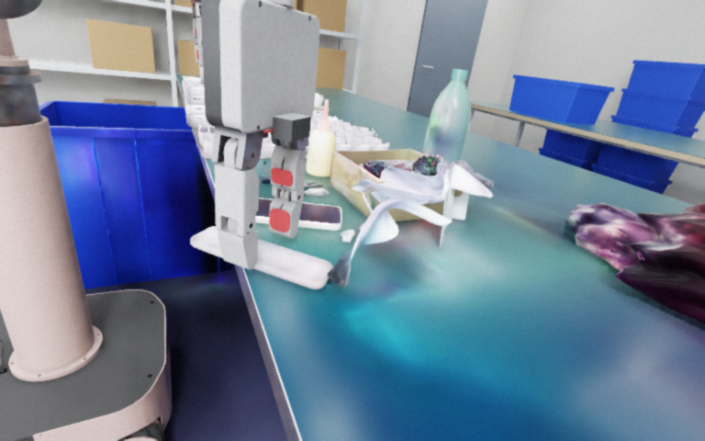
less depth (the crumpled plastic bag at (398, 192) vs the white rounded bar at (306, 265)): the white rounded bar
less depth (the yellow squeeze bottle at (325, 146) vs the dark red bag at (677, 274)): the dark red bag
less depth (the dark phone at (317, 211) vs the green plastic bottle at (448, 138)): the dark phone
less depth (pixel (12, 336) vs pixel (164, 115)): pixel (12, 336)
